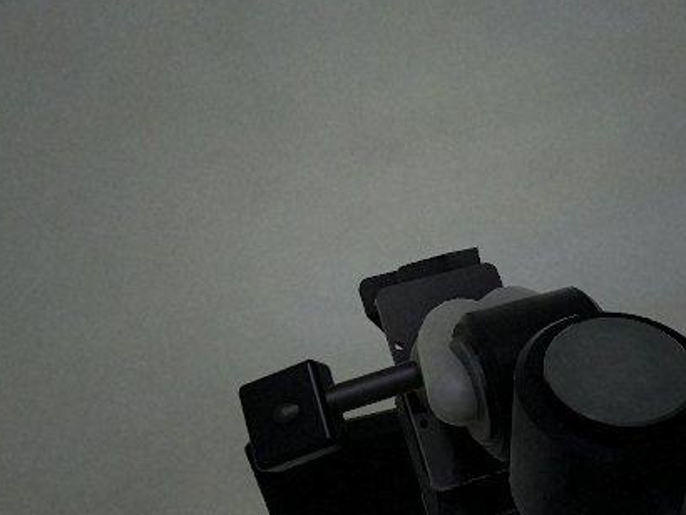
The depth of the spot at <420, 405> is 47 centimetres.
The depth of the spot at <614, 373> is 29 centimetres.
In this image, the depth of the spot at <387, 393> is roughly 45 centimetres.
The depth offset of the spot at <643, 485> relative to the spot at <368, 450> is -36 centimetres.
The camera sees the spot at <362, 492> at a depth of 65 centimetres.
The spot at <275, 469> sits 45 centimetres from the camera.
